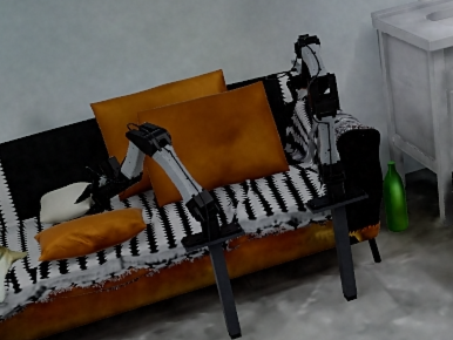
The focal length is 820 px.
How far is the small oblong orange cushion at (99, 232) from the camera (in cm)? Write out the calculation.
Physical span ≈ 36.1 cm
Edges: (39, 247), (144, 221)
Span in pixels = √((144 - 39)² + (247 - 221)²) = 108 px
Depth = focal length × physical span / span in pixels = 820 × 36.1 / 108 = 274.1 cm
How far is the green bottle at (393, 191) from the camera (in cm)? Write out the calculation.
Physical span ≈ 31.1 cm
Edges: (391, 161), (398, 232)
Span in pixels = √((398 - 391)² + (232 - 161)²) = 71 px
Depth = focal length × physical span / span in pixels = 820 × 31.1 / 71 = 359.2 cm
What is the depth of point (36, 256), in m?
2.89
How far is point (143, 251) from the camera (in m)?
2.87
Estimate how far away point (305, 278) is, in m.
3.26
